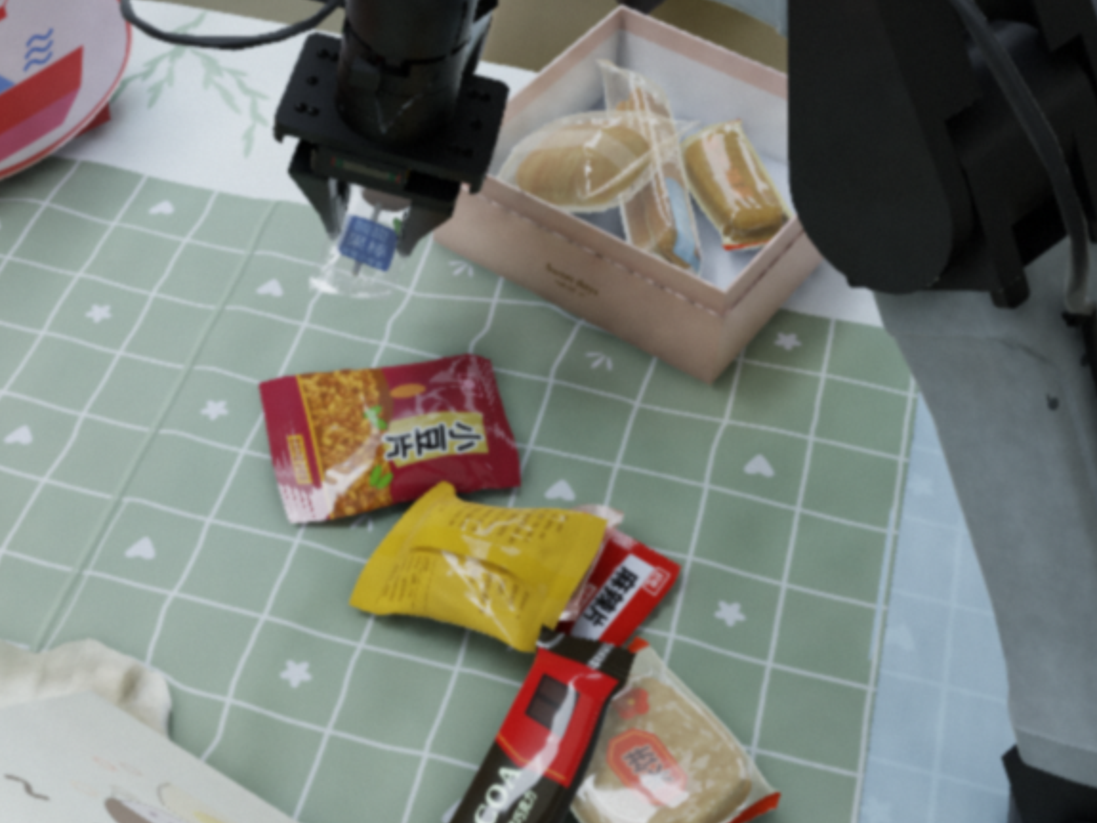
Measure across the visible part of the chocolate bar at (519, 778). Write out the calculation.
True size ≈ 4.3 cm
Edges: (482, 760), (570, 803)
Size in pixels = √((570 - 482)² + (803 - 760)²) = 98 px
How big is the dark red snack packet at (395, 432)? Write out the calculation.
True size ≈ 12.9 cm
Edges: (271, 454), (505, 413)
Size in pixels = √((505 - 271)² + (454 - 413)²) = 238 px
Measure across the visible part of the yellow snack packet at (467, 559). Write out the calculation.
True size ≈ 10.1 cm
Edges: (383, 538), (573, 587)
Size in pixels = √((573 - 383)² + (587 - 538)²) = 196 px
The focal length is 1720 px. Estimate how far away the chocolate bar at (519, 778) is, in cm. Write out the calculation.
Distance from the camera = focal length · true size / size in pixels = 1720 · 4.3 / 98 = 75.5 cm
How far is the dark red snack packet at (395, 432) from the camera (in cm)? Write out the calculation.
Distance from the camera = focal length · true size / size in pixels = 1720 · 12.9 / 238 = 93.2 cm
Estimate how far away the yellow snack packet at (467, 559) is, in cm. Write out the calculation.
Distance from the camera = focal length · true size / size in pixels = 1720 · 10.1 / 196 = 88.6 cm
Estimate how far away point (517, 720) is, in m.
0.772
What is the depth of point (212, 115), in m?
1.126
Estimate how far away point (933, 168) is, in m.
0.511
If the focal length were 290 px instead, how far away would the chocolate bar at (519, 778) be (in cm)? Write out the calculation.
Distance from the camera = focal length · true size / size in pixels = 290 · 4.3 / 98 = 12.7 cm
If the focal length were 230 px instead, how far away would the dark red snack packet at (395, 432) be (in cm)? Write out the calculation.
Distance from the camera = focal length · true size / size in pixels = 230 · 12.9 / 238 = 12.5 cm
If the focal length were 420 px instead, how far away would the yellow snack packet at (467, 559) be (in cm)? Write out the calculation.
Distance from the camera = focal length · true size / size in pixels = 420 · 10.1 / 196 = 21.6 cm
